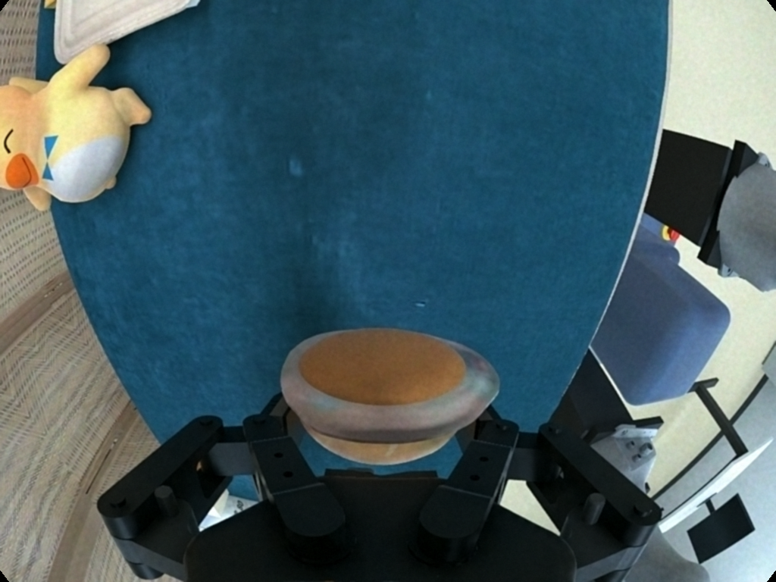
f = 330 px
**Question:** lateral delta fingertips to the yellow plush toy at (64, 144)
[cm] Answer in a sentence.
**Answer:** My estimate is 24.5 cm left.

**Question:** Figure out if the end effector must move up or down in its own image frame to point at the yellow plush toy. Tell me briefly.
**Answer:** Up, in the camera frame.

